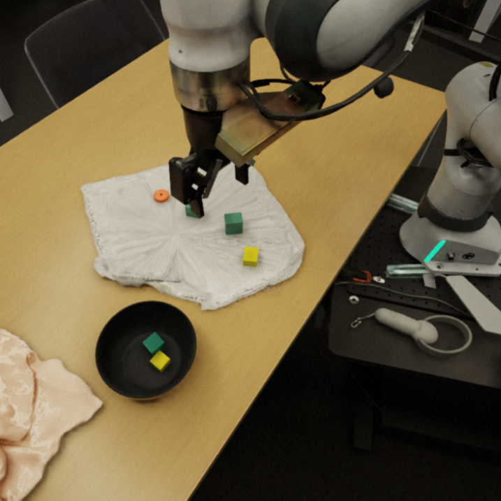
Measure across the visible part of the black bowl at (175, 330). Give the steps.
True span ≈ 16.9 cm
Edge pixels: (95, 350), (196, 350)
Span in pixels = 196 - 95 = 101 px
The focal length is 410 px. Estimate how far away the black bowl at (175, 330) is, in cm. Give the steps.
Distance = focal length * true span / span in pixels = 410 * 16.9 / 101 = 68.6 cm
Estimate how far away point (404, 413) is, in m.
1.412
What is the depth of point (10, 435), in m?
0.648
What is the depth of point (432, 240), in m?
0.864
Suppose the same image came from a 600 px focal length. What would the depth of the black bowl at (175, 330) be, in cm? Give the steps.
Distance = focal length * true span / span in pixels = 600 * 16.9 / 101 = 100.4 cm
